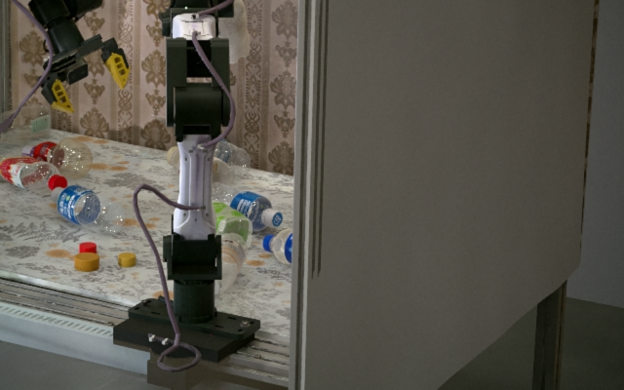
How far would I have to move to get from the plastic bottle located at 111,219 to the point at 71,236 in a straight line? Answer: 0.07 m
I need to know which of the point at 300,267 and the plastic bottle located at 111,219 is farther from the camera. Answer: the plastic bottle located at 111,219
What's the camera depth reading for the point at 325,352? Answer: 2.88 m
